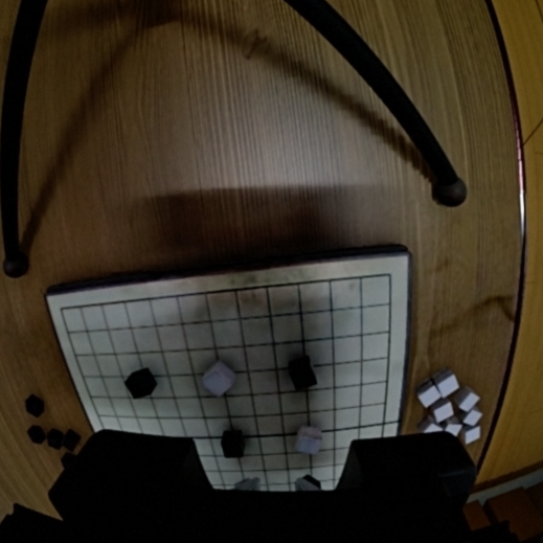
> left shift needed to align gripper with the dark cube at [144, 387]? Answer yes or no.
yes
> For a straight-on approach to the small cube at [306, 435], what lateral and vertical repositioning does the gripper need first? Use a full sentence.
Aligning the claw with the small cube at [306, 435] in the gripper's frame takes 0.5 in to the right and 0.6 in up.
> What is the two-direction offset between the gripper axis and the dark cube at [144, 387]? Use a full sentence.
The sideways and vertical offset from the gripper's axis to the dark cube at [144, 387] is 2.7 in to the left and 1.6 in up.
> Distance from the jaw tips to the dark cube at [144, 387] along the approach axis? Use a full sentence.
To be level with the dark cube at [144, 387], the gripper must still advance 0.8 in.
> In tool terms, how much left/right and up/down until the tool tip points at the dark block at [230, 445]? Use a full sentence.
To line the gripper up with the dark block at [230, 445], it should move 1.0 in to the left and 0.3 in up.
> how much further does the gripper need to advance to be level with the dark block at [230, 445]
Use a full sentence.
The approach-axis offset between the TCP and the dark block at [230, 445] is 0.8 in.
